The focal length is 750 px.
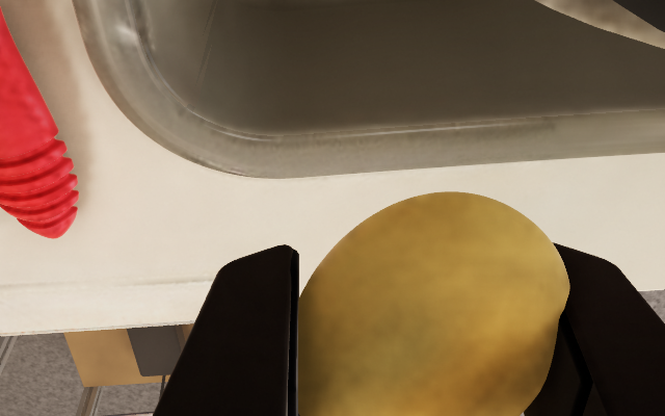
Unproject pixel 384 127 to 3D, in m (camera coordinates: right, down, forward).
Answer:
(0.012, -0.018, 0.170)

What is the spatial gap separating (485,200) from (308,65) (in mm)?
102

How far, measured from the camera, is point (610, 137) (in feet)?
0.56

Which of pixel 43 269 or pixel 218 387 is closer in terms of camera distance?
pixel 218 387

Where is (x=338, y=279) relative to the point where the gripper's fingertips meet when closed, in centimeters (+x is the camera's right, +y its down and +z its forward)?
(-1.2, -0.4, -1.9)

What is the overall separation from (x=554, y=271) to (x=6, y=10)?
12.5 cm

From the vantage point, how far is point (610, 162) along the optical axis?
0.600 feet

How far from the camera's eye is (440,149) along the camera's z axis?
0.17 metres

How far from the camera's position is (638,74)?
179mm

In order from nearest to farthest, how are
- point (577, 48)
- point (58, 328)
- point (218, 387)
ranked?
point (218, 387), point (577, 48), point (58, 328)

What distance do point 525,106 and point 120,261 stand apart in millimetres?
109

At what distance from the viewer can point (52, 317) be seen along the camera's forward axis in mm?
208

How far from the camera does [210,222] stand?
0.19m

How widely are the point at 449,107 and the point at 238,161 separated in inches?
1.97

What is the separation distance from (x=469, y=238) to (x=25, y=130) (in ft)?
0.35

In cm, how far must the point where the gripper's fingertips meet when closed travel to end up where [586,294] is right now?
2.8

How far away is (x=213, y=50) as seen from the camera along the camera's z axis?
0.616 feet

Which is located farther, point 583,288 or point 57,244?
point 57,244

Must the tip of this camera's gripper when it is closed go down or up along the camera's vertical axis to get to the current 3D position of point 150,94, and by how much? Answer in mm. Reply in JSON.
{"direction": "up", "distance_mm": 38}

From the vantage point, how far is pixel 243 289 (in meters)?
0.10

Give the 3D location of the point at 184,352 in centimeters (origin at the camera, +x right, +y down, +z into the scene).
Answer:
(-1.8, 1.7, 9.0)

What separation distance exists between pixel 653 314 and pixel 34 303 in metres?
0.16

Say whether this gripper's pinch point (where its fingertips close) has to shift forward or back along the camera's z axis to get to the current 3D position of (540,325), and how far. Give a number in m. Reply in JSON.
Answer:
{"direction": "back", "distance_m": 0.022}

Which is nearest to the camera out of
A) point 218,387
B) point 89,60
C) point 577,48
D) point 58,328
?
point 218,387

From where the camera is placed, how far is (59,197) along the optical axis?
0.563ft

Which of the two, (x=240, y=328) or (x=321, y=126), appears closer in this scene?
(x=240, y=328)

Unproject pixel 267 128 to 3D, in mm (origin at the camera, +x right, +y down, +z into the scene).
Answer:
(-15, -18, 171)
